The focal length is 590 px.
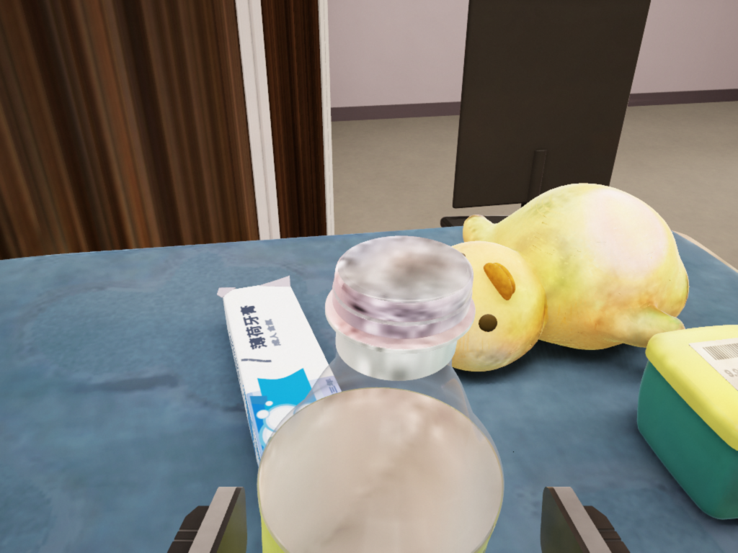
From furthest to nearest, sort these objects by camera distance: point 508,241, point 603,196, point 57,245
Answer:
1. point 57,245
2. point 508,241
3. point 603,196

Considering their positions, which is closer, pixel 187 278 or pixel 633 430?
pixel 633 430

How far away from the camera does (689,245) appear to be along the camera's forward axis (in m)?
0.584

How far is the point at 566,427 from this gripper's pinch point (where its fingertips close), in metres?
0.230

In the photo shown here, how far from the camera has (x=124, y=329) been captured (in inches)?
18.15

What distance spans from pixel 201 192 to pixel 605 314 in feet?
2.762

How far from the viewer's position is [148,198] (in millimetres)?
994

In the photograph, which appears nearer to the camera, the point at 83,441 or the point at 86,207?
the point at 83,441

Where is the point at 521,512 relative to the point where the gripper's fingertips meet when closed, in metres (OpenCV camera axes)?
(0.075, 0.059, 0.142)

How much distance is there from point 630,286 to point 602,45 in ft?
3.034

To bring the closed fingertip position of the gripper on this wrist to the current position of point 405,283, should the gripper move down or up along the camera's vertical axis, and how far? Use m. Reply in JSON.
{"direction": "up", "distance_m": 0.066}

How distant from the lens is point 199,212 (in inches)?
42.84

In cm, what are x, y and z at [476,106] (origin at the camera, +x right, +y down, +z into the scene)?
(20.9, -33.2, 115.5)

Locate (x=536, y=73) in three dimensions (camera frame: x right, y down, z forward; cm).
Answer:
(32.4, -39.3, 114.4)

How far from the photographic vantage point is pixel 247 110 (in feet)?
3.564

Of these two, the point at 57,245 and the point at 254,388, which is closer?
the point at 254,388

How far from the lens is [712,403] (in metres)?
0.294

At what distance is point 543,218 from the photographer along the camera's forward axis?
41.4 cm

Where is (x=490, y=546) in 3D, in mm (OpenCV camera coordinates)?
(62, 137, 301)

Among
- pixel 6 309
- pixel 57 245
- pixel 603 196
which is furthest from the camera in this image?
pixel 57 245

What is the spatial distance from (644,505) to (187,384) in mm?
292

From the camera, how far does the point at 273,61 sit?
44.40 inches

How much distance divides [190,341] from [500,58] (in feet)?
2.945

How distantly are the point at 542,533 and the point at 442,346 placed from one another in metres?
0.091

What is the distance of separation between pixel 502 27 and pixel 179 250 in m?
0.798

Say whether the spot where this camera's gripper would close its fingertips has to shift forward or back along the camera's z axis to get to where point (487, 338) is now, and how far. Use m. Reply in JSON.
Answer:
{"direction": "forward", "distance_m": 0.208}

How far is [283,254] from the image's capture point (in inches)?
22.30
